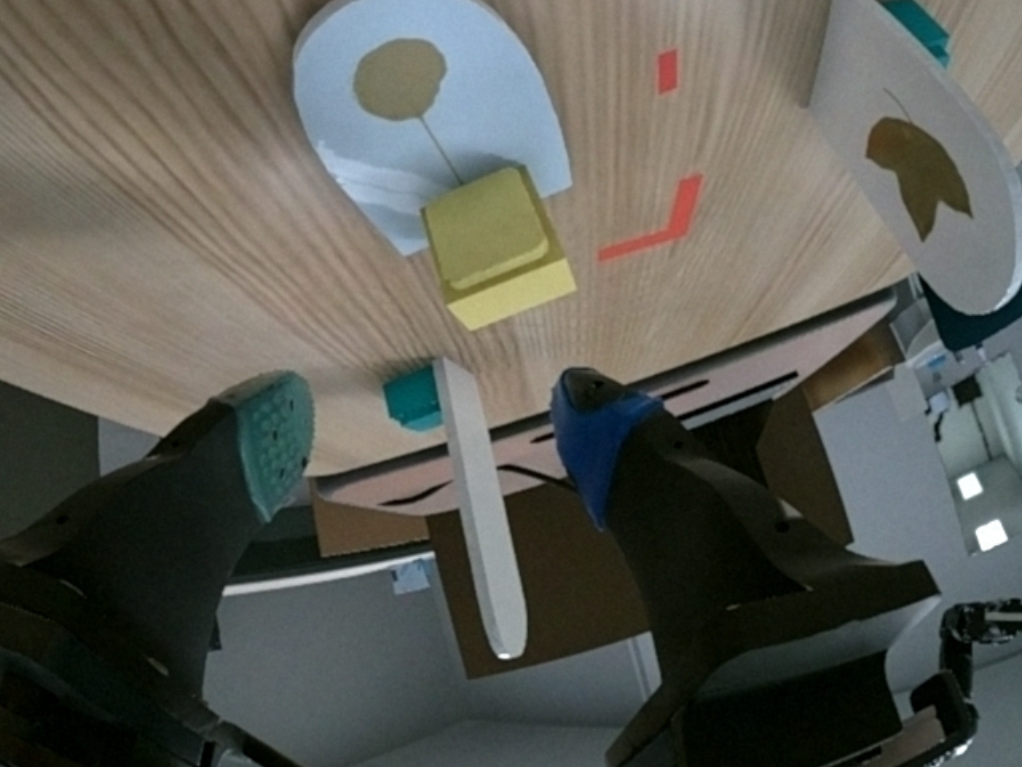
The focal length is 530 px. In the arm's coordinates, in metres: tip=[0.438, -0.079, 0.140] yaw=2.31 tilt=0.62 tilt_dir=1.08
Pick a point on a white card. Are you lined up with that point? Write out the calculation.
White card: pixel (456, 139)
Going straight down, the gripper lands at: (392, 212)
Error right in the image: about 0.019 m
Error up in the image: about 0.022 m
Image right, in the arm's axes = (cos(yaw), sin(yaw)) = (cos(2.31), sin(2.31)) = (-0.674, 0.739)
Image up, in the arm's axes = (-sin(yaw), cos(yaw)) = (-0.739, -0.674)
Move = error right * image right + error up * image up = 0.019 * (-0.674, 0.739) + 0.022 * (-0.739, -0.674) = (-0.029, -0.001) m
Target = tip + move = (0.438, -0.079) + (-0.029, -0.001) = (0.409, -0.080) m
Length of the move = sqrt((-0.029)^2 + (-0.001)^2) = 0.029 m
Lined up (within 0.02 m)? 0.029 >= 0.02, so no
